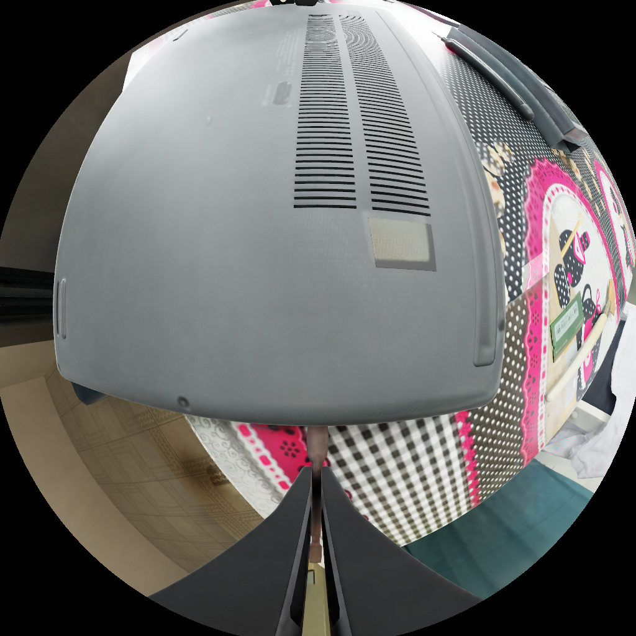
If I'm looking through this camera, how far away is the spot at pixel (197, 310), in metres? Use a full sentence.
The z-distance from the camera to the spot at pixel (197, 310) is 0.064 metres.
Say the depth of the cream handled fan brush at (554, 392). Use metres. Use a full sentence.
Seen from the camera, the cream handled fan brush at (554, 392) lies at a depth of 0.090 metres.
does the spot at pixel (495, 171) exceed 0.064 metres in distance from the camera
yes
